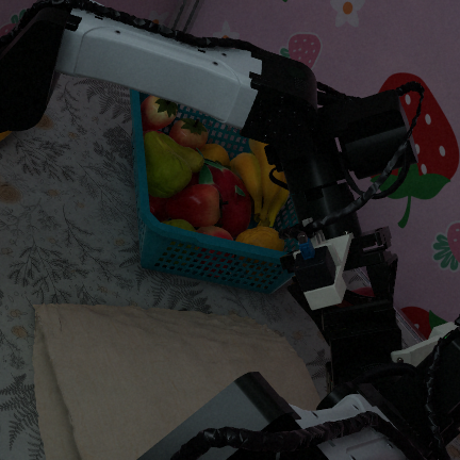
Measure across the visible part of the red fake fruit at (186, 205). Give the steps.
True span ≈ 7.6 cm
Opposite edges: (166, 205), (222, 205)
Span in the image = 222 - 166 = 56 px
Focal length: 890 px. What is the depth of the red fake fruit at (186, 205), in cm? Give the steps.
Distance from the camera = focal length * true span / span in the image = 890 * 7.6 / 56 = 120.8 cm
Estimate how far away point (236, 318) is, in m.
1.15
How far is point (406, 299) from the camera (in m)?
1.34
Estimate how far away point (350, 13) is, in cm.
133.5
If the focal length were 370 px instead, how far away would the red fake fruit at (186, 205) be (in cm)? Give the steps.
Distance from the camera = focal length * true span / span in the image = 370 * 7.6 / 56 = 50.2 cm
